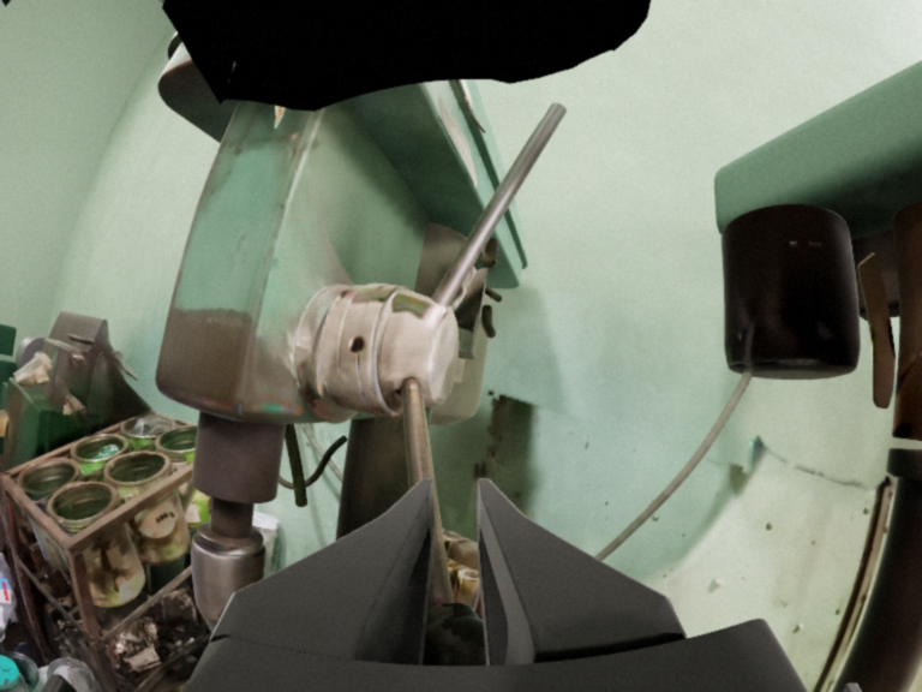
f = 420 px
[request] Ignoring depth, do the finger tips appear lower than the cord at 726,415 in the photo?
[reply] Yes.
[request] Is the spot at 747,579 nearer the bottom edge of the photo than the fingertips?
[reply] Yes.
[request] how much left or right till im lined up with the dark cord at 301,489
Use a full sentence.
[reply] The off-center distance of the dark cord at 301,489 from the gripper centerline is 133 mm to the left.
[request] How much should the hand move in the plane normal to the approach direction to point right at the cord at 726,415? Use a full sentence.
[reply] To center the cord at 726,415 on the tool axis, the gripper moves 236 mm to the right and 79 mm down.
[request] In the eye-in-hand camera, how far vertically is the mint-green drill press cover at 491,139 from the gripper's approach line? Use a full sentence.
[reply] Measured in the wrist cam image, the mint-green drill press cover at 491,139's vertical distance from the end effector's aim line is 140 mm up.
